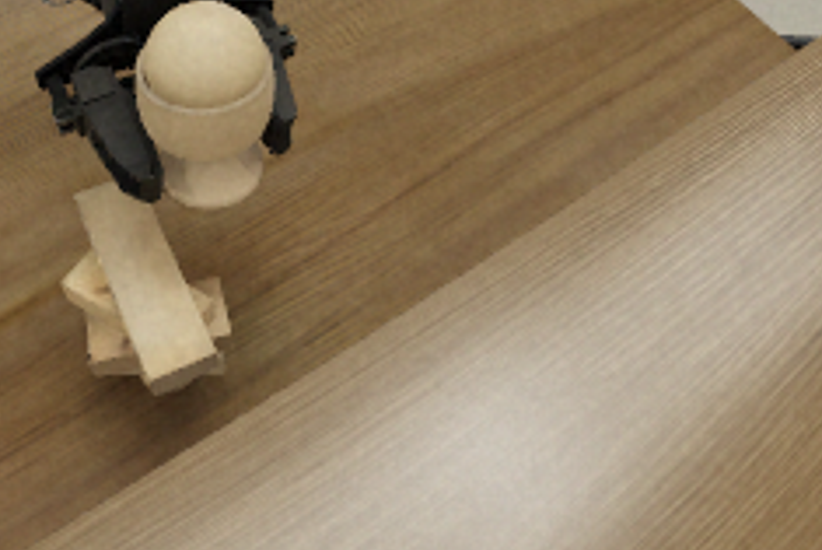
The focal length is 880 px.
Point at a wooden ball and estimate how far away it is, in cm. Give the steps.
Location: (183, 64)
Edges: (143, 54), (265, 54)
Apparent size = 265 − 143 = 122 px
Real size ≈ 4.1 cm
Distance = focal length × real size ÷ apparent size = 880 × 4.1 ÷ 122 = 29.6 cm
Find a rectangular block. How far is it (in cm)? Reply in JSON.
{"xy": [127, 246], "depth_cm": 35.8}
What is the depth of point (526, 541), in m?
0.258
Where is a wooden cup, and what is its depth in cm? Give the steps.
Location: (194, 152)
Edges: (143, 126), (265, 126)
Apparent size = 265 − 143 = 122 px
Real size ≈ 4.2 cm
Distance = focal length × real size ÷ apparent size = 880 × 4.2 ÷ 122 = 30.3 cm
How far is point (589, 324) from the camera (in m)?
0.294
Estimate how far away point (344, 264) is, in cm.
46.0
